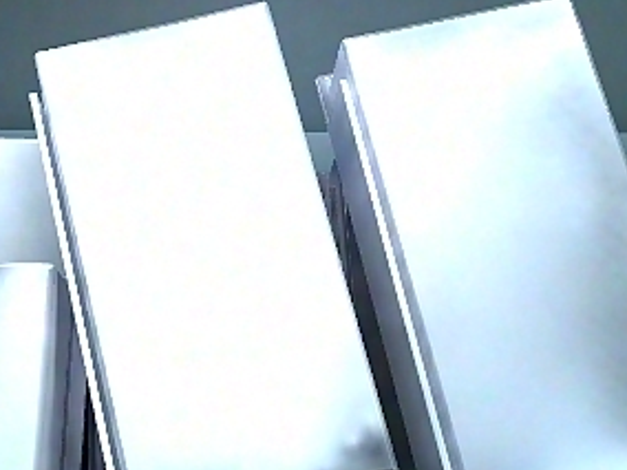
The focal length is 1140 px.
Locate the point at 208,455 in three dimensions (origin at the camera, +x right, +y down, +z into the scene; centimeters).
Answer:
(-2.0, 4.1, 22.0)

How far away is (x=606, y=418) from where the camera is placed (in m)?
0.227

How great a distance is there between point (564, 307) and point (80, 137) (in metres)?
0.102

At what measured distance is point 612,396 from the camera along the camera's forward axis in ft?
0.748

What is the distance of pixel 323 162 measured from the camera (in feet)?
1.307

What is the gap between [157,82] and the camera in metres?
0.235

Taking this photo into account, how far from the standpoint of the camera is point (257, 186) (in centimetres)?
23.2

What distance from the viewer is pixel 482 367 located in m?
0.227

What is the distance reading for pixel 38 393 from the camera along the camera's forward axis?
0.722 ft

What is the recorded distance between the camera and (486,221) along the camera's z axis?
0.767ft

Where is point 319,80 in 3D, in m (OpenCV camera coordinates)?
(0.001, -0.037, 0.269)

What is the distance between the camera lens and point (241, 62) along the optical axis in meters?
0.237

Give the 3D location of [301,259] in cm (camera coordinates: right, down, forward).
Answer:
(-0.3, 0.5, 22.9)

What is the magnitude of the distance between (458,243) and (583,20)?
0.225 m

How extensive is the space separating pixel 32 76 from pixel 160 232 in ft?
0.665
